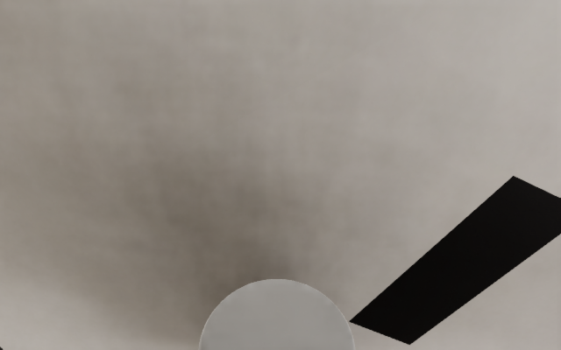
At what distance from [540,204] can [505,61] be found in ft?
0.16

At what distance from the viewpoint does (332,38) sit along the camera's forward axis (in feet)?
0.34

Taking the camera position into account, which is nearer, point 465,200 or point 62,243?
point 465,200

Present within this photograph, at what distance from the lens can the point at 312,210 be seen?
136 millimetres

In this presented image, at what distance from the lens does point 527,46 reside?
0.325ft

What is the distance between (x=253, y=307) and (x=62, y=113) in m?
0.08

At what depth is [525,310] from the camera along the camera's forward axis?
15.4cm

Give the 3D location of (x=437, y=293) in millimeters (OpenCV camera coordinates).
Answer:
(57, 43, 153)

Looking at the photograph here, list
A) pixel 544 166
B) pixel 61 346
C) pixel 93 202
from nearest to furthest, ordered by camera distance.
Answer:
pixel 544 166 → pixel 93 202 → pixel 61 346

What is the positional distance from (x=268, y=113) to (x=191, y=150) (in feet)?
0.09

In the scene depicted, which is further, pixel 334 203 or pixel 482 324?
pixel 482 324

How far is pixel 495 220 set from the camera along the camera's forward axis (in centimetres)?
13.0

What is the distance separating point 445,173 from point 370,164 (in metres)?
0.02

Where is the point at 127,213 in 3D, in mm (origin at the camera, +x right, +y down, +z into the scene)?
(-52, 13, 144)

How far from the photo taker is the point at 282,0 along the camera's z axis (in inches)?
3.87

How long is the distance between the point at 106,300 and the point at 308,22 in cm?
14.0

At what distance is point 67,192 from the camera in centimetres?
14.1

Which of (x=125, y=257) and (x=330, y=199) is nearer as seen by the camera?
(x=330, y=199)

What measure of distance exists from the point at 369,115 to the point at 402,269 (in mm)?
62

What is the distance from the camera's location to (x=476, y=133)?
114mm

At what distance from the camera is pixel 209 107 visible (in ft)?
0.38

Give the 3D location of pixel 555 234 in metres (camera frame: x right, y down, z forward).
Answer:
(0.085, 0.019, 0.132)

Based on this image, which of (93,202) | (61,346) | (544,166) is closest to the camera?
(544,166)
